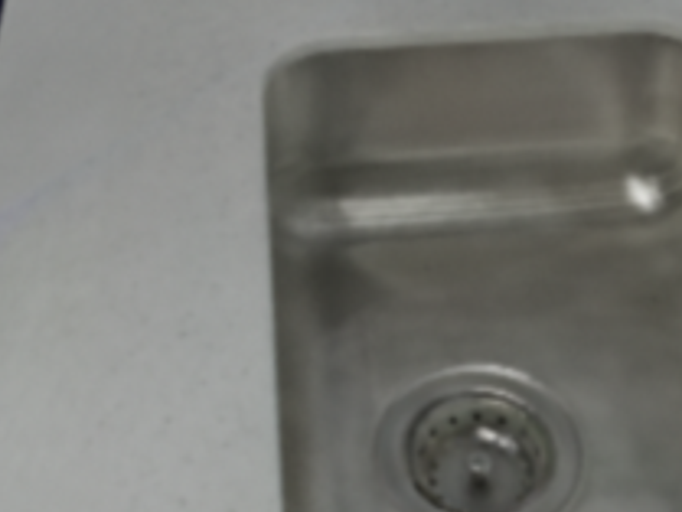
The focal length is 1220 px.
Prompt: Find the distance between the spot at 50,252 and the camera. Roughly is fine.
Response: Estimated at 60 centimeters.

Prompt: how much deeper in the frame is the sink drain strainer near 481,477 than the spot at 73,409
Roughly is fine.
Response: Estimated 17 centimeters.

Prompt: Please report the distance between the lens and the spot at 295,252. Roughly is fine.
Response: The camera is 80 centimeters from the spot at 295,252.

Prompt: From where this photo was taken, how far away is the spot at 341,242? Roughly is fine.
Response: Its depth is about 80 centimeters.

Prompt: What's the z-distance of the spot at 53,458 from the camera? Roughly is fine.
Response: Roughly 51 centimeters.

